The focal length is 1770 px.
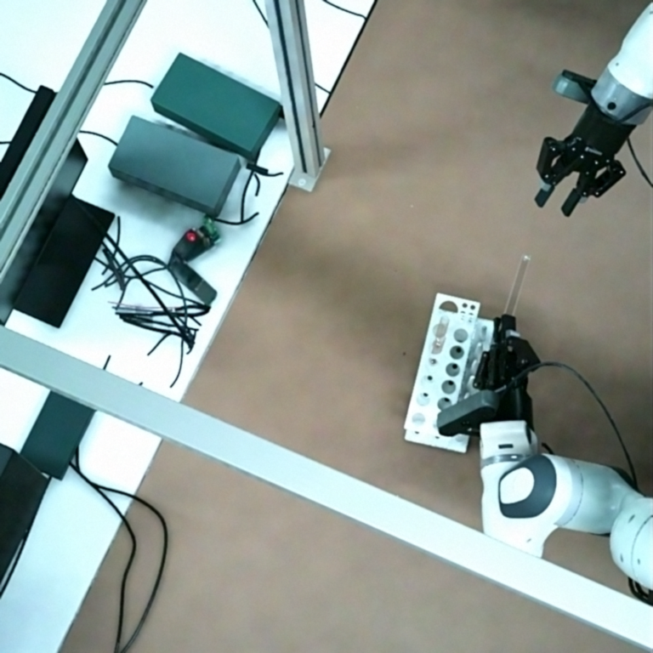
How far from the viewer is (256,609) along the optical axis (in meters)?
2.841

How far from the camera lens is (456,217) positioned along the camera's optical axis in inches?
117.86

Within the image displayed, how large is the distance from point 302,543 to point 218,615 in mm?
176

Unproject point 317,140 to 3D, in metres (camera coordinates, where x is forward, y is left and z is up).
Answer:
(2.892, 0.015, 0.303)

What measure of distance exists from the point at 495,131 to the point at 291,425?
0.616 metres

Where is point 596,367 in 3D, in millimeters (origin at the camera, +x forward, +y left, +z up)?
(2917, -444, -68)

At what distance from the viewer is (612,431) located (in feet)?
9.477

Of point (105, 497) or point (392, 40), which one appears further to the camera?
point (392, 40)

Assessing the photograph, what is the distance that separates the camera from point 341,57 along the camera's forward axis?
121.27 inches

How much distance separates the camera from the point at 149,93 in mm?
3079

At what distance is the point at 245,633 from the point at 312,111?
0.833 meters

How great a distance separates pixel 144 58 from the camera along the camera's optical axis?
10.159 feet

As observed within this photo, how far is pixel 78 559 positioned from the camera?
287.8 centimetres

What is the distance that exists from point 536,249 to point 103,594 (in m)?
0.914

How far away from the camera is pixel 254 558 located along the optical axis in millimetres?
2862

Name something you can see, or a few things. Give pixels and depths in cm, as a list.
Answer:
- power supply [185, 103]: 301.3 cm

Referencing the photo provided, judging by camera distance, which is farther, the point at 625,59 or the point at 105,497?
the point at 105,497

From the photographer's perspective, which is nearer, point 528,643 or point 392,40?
point 528,643
